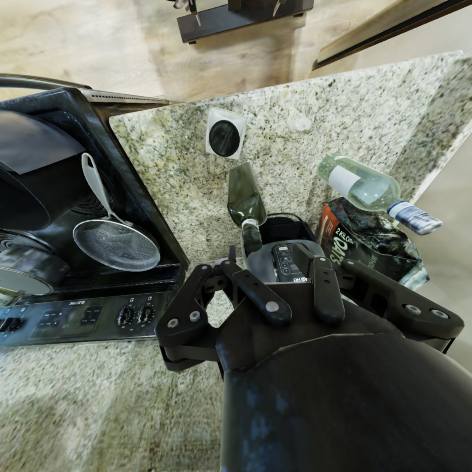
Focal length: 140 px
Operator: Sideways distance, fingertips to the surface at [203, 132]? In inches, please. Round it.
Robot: left 4 inches
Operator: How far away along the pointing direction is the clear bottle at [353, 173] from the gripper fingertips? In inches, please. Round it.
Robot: 8 inches
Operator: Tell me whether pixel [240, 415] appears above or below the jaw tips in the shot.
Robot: below
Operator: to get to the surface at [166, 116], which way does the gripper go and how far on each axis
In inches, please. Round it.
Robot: left 8 inches / up 9 inches / forward 11 inches
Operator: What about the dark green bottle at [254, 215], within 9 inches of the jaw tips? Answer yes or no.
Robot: yes
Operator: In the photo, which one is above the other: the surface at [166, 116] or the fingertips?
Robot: the surface at [166, 116]
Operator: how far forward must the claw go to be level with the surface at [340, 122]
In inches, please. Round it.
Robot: 12 inches
